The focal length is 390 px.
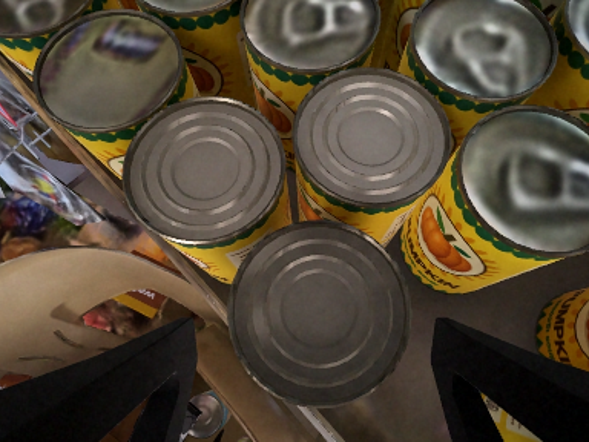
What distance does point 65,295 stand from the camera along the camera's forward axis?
48.8cm

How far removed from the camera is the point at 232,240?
127mm

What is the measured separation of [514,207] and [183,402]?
113 mm

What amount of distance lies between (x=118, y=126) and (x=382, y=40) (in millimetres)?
150

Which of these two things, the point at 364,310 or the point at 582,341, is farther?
the point at 582,341

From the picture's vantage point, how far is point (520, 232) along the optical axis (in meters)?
0.12

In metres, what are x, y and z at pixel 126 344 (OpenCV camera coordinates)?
(-0.032, 0.024, 0.076)

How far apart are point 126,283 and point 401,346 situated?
1.661ft

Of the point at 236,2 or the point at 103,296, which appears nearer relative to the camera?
the point at 236,2

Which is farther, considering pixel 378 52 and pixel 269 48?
pixel 378 52

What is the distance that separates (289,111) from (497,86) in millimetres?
81

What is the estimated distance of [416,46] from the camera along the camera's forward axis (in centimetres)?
14.6

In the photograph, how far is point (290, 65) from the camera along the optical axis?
14.5cm

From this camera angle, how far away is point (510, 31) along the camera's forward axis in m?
0.15

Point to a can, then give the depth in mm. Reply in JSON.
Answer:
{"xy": [301, 315], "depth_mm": 117}

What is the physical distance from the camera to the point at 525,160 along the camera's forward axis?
13.0 cm

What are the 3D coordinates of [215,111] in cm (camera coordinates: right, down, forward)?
(-2.8, -3.9, 14.0)

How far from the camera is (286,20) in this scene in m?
0.15
